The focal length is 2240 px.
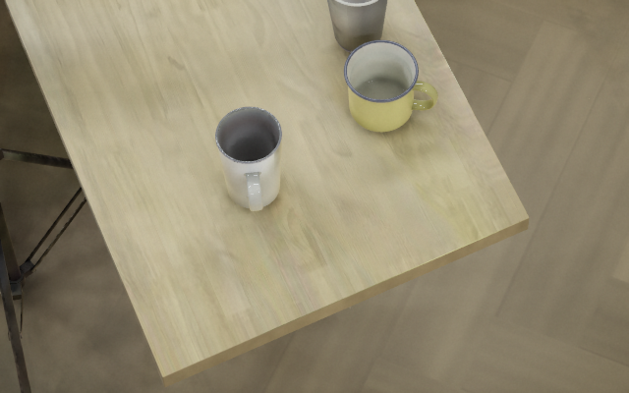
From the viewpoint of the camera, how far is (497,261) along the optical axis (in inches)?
142.49

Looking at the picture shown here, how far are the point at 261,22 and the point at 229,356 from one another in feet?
1.633

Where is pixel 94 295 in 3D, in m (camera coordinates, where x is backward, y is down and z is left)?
(-3.609, 0.159, 0.353)

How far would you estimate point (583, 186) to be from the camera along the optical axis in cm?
368.7

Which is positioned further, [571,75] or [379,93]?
[571,75]

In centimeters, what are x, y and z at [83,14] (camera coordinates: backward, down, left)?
(-306.6, -24.9, 31.6)

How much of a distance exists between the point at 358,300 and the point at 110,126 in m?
0.414

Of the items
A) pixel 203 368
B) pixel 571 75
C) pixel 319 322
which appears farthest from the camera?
pixel 571 75

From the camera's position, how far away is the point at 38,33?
10.010 ft

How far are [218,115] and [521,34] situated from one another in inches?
39.71

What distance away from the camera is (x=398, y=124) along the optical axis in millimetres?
2944

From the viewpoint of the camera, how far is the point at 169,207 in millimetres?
2905

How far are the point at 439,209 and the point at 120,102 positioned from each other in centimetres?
45.4

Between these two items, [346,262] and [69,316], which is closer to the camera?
[346,262]

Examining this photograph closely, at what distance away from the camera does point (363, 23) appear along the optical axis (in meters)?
2.941

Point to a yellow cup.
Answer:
(387,77)

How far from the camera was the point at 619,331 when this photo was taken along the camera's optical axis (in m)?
3.549

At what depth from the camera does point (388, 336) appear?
355.6 cm

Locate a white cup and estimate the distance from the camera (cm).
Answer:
(238,138), 287.3 cm
